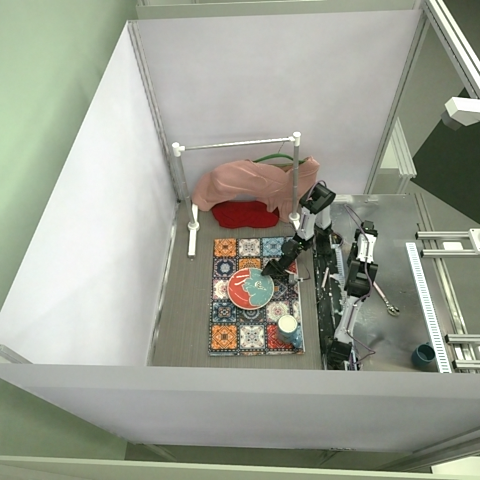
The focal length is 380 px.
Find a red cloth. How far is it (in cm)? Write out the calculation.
Pixel: (255, 215)
Edge pixels: (213, 215), (279, 214)
Apparent span = √((279 − 213)² + (215 − 214)²) = 66 px
Real span ≈ 35.0 cm
Distance from the camera = focal length × real span / apparent span = 380 × 35.0 / 66 = 201.5 cm
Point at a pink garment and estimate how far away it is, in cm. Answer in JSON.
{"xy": [211, 187], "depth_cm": 193.8}
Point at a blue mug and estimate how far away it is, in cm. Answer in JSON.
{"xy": [286, 330], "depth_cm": 151.6}
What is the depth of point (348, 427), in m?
1.039
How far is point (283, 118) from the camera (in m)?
1.695
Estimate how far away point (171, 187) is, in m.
2.037
